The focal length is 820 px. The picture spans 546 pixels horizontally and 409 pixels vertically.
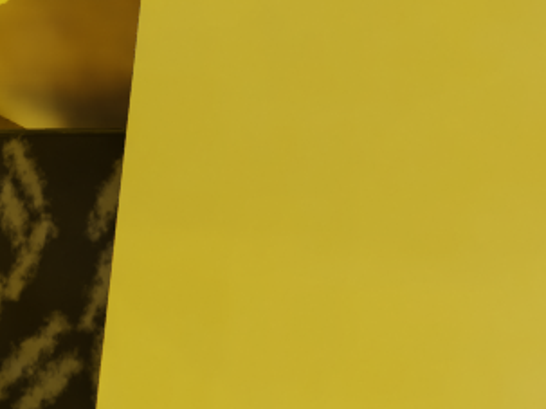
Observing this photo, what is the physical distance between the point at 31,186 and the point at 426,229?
17.4 cm

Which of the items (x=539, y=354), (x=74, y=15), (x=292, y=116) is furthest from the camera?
(x=74, y=15)

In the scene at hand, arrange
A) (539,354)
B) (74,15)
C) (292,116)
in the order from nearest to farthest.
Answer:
(539,354), (292,116), (74,15)

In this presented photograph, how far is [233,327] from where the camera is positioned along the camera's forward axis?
0.442ft

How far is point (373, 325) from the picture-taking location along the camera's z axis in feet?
0.411

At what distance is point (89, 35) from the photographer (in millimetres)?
230

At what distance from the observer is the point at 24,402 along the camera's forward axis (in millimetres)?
251

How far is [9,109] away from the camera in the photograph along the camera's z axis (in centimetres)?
31.5

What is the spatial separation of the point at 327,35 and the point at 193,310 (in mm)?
51

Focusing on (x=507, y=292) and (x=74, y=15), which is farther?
(x=74, y=15)

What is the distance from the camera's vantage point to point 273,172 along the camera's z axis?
0.449 ft

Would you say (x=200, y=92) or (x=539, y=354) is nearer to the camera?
(x=539, y=354)

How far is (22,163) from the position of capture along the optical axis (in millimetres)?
268

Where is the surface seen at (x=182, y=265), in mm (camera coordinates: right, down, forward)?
(-16, 11, 141)

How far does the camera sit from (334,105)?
135 millimetres

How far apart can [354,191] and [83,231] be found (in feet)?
0.479

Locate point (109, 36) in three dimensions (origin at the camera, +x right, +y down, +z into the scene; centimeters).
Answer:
(-4.6, -4.7, 23.0)

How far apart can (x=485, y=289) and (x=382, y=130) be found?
2.9 centimetres

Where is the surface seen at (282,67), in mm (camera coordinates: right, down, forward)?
(1, -23, 140)

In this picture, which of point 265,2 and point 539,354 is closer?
point 539,354

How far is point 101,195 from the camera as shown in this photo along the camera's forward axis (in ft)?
0.844

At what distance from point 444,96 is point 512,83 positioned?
1.0 centimetres

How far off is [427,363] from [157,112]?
65mm
